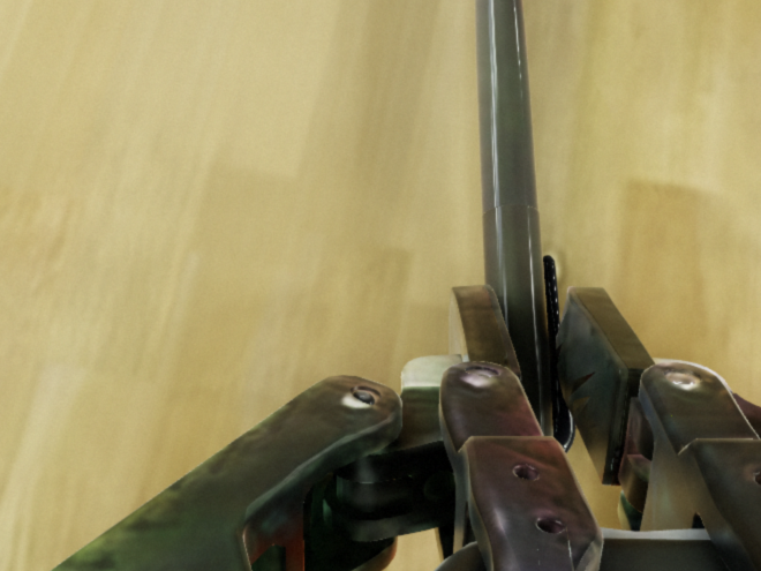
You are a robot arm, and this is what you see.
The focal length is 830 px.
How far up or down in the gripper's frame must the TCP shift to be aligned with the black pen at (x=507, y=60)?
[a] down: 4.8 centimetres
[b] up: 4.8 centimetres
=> [b]
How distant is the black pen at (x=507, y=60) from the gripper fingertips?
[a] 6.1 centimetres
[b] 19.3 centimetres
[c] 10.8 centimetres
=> [a]
